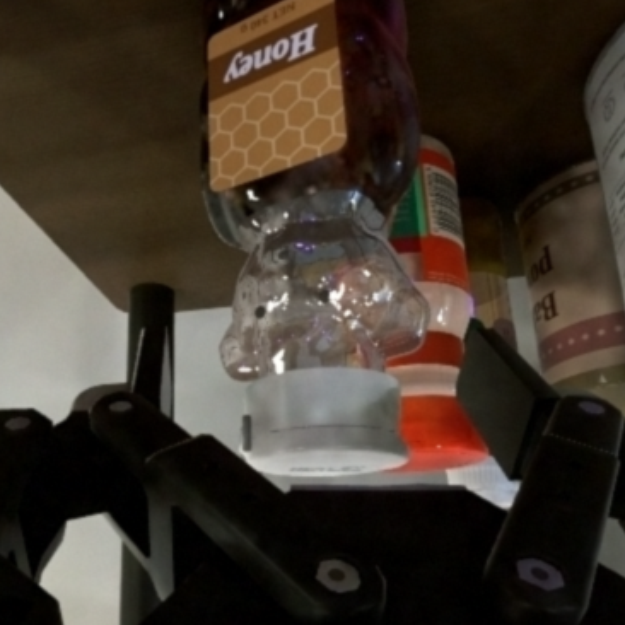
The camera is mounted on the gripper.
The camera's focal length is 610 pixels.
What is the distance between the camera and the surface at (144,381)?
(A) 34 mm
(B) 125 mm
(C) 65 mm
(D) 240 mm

(B) 125 mm

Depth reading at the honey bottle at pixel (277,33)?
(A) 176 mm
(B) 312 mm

(A) 176 mm

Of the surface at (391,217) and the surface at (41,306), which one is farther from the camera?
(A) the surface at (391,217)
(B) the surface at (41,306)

(B) the surface at (41,306)

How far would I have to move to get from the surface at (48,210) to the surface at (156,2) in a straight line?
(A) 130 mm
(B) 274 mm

(A) 130 mm

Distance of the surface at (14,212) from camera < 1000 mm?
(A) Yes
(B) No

(A) Yes

